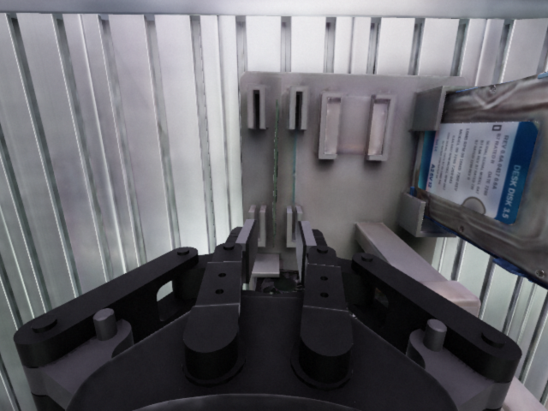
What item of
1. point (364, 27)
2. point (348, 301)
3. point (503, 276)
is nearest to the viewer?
point (348, 301)

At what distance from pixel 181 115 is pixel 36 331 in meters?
0.222

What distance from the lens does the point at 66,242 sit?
303mm

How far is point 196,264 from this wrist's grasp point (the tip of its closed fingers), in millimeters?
56

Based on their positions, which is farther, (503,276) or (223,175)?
(503,276)

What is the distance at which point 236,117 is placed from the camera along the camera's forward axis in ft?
0.827

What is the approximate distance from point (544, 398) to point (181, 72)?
61.7cm

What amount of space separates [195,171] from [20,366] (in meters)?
0.350

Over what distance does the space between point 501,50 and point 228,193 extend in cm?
30.1

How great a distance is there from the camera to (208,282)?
8.2 cm

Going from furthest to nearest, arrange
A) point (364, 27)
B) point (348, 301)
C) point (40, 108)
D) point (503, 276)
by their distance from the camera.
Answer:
1. point (503, 276)
2. point (40, 108)
3. point (364, 27)
4. point (348, 301)

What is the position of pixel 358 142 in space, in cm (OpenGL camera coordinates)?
(8.2, 6.1, -24.8)

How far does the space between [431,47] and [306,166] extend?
15.5 centimetres

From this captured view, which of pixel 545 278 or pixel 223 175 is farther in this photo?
pixel 223 175

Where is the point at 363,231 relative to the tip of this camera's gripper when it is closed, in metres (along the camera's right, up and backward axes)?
(0.085, -0.005, -0.092)

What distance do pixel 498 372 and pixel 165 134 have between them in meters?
0.290

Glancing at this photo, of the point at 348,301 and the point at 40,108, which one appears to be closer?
the point at 348,301

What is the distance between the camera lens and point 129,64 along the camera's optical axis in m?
0.242

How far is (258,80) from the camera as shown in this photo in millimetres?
235

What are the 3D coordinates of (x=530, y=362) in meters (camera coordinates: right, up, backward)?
(0.338, -0.207, -0.329)

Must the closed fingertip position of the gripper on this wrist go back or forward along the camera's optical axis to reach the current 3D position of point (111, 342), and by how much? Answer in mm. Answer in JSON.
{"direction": "back", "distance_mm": 80}

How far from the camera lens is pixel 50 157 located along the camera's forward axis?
0.874 feet

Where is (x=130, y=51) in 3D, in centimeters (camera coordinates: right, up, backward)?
(-13.0, 13.9, -23.9)

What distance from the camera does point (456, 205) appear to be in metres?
0.190

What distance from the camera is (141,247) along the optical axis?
30.6cm

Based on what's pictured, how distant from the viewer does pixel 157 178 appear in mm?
270

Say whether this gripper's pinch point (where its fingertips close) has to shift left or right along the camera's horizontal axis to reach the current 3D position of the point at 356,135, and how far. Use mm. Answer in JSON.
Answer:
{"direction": "right", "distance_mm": 78}
